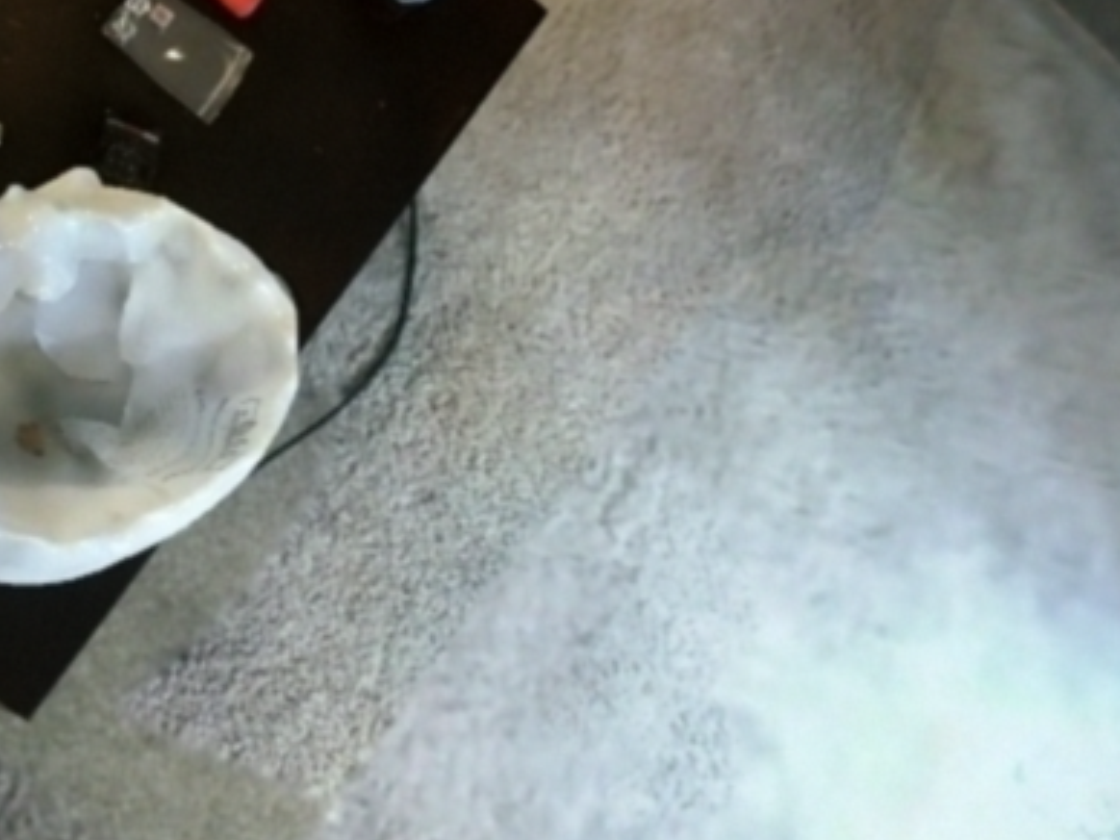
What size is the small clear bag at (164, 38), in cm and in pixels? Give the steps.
True size ≈ 11.3 cm
Edges: (121, 6), (233, 90)
Size in pixels = sqrt((233 - 121)^2 + (90 - 6)^2) = 140 px
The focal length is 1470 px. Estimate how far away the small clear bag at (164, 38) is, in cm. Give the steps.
Distance from the camera = focal length * true size / size in pixels = 1470 * 11.3 / 140 = 118.7 cm
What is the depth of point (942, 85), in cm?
209.9
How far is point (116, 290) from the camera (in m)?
0.982
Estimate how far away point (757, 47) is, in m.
1.983
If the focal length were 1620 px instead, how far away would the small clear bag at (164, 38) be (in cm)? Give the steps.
Distance from the camera = focal length * true size / size in pixels = 1620 * 11.3 / 140 = 130.8 cm
